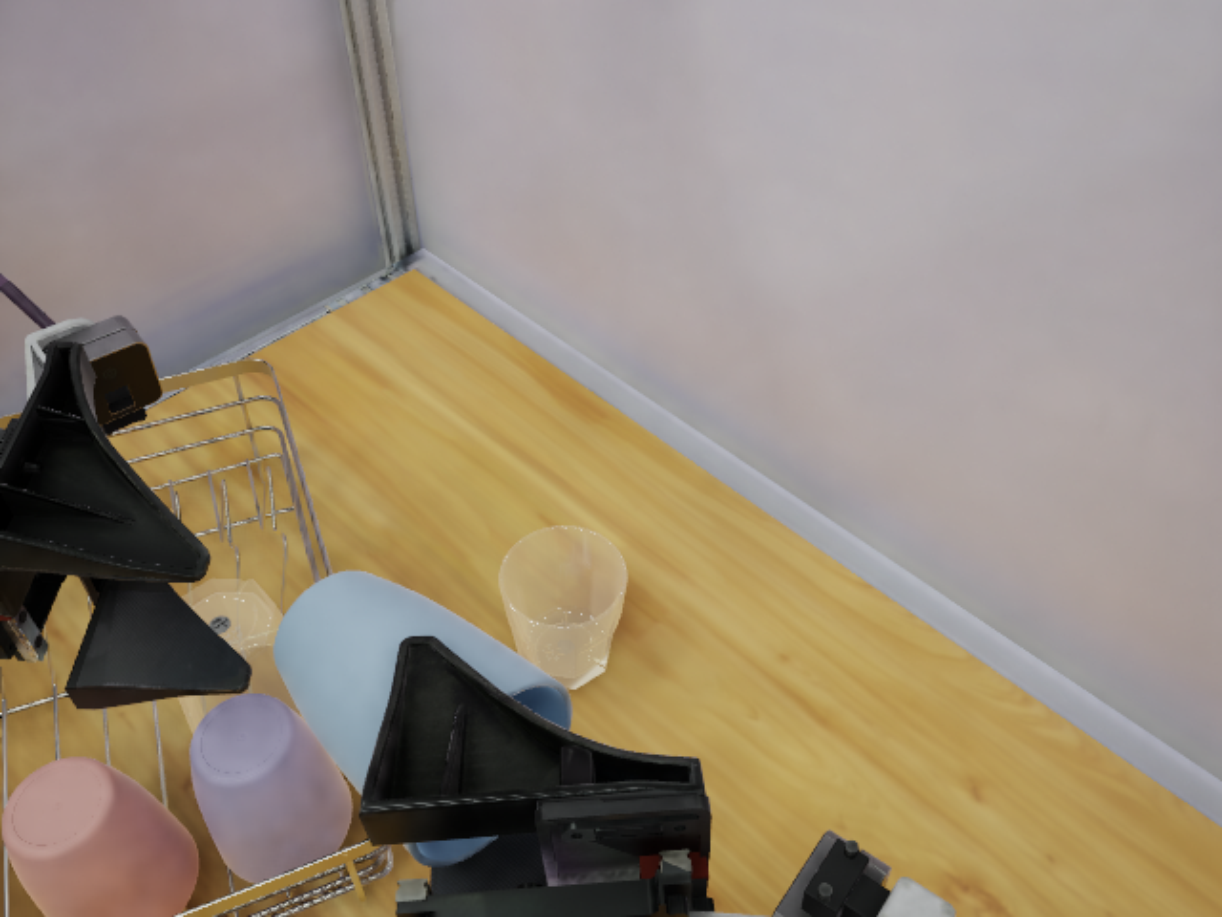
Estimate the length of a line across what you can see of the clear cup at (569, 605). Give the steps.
Actual size ≈ 7.9 cm
Edges: (500, 587), (618, 619)
Size in the image = √((618 − 500)² + (619 − 587)²) = 122 px
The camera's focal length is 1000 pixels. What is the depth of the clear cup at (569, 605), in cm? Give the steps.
Depth = focal length × actual size ÷ size in the image = 1000 × 7.9 ÷ 122 = 64.8 cm
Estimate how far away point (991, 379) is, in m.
0.634
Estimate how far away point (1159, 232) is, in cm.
51.2
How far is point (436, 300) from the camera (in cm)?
99.0
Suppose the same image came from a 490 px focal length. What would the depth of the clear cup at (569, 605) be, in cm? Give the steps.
Depth = focal length × actual size ÷ size in the image = 490 × 7.9 ÷ 122 = 31.7 cm
